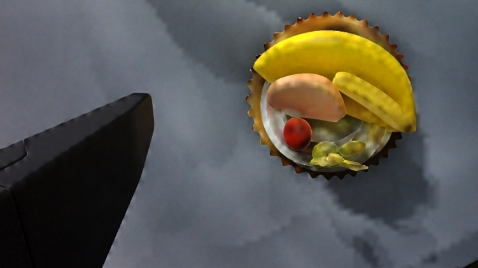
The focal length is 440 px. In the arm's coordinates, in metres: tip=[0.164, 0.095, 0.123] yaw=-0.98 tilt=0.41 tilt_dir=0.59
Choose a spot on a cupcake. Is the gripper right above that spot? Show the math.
Cupcake: pixel (331, 73)
Spot straight below the gripper: (308, 106)
Gap right in the picture ≈ 0.007 m
Gap up in the picture ≈ 0.012 m
Picture right, in the arm's axes = (cos(yaw), sin(yaw)) = (cos(-0.98), sin(-0.98)) = (0.557, -0.830)
Picture up, in the arm's axes = (-sin(yaw), cos(yaw)) = (0.830, 0.557)
Move = gap right * picture right + gap up * picture up = 0.007 * (0.557, -0.830) + 0.012 * (0.830, 0.557) = (0.014, 0.001) m
Goal = tip + move = (0.164, 0.095) + (0.014, 0.001) = (0.178, 0.096) m
Length of the move = sqrt(0.014^2 + 0.001^2) = 0.014 m
Lined up (within 0.02 m)? 0.014 < 0.02, so yes
